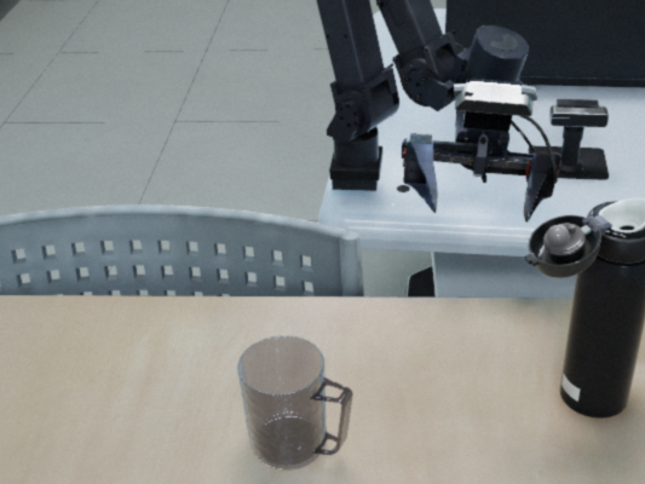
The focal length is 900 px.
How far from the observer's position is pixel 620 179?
1.283 metres

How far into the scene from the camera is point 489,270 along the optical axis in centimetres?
140.6

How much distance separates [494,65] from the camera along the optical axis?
0.984 metres

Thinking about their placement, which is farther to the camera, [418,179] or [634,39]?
[634,39]

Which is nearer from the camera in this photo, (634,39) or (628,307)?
(628,307)

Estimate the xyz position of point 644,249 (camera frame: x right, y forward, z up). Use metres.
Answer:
(0.268, 0.751, -0.007)

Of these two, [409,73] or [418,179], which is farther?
[409,73]

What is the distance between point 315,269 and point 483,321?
205 millimetres

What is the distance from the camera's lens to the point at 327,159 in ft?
9.152

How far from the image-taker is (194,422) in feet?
2.883

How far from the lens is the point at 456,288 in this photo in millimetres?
1439

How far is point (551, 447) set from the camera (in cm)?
83.5

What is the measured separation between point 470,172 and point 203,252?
0.439 m

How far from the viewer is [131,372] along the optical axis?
0.942 meters

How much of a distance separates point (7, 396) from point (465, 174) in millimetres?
705

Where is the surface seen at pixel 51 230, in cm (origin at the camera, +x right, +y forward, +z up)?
(-32.8, 108.6, 1.4)

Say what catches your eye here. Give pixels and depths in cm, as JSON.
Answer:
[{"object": "black insulated cup", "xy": [600, 261], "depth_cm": 76.9}, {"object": "transparent cup", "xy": [293, 363], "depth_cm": 84.2}]

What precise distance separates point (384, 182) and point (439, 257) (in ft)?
0.594
